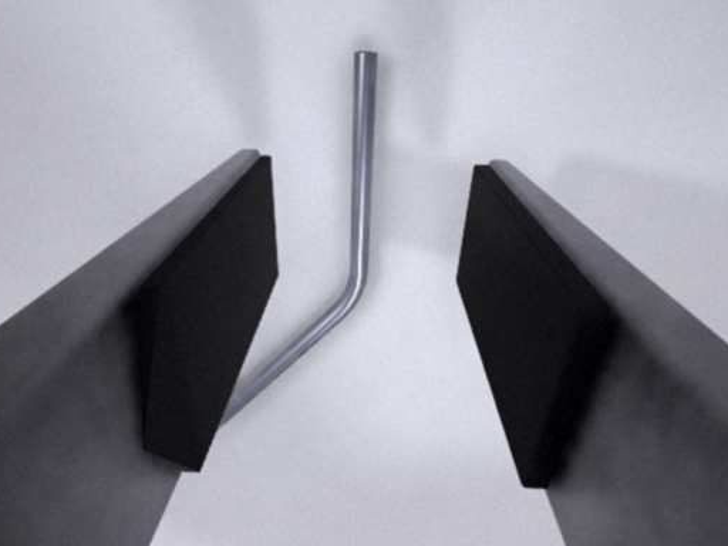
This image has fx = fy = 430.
[request] Can you estimate how far point x=566, y=464 is from the silver metal straw at x=359, y=182?
[reply] 9 centimetres.
[request] Of the two, the silver metal straw at x=359, y=182 and point x=495, y=231, which one is farther back?
[reply] The silver metal straw at x=359, y=182.
[request] Say which is nearer to the lens: point x=492, y=181 or point x=53, y=320.
[reply] Point x=53, y=320.
